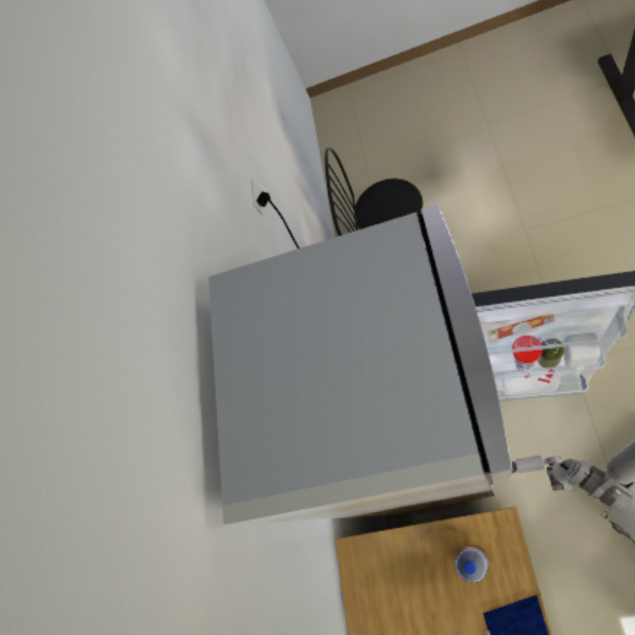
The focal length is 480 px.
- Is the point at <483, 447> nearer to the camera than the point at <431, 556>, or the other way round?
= point at <483, 447>
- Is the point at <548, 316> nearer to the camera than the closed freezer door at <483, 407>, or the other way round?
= closed freezer door at <483, 407>
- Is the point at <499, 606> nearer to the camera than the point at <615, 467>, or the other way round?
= point at <615, 467>
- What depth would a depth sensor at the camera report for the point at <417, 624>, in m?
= 1.44
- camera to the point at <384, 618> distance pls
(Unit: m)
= 1.48
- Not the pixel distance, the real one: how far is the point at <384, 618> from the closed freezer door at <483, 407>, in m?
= 1.01
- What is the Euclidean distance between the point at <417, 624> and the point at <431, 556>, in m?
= 0.20
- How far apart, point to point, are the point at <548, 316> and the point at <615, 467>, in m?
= 0.51
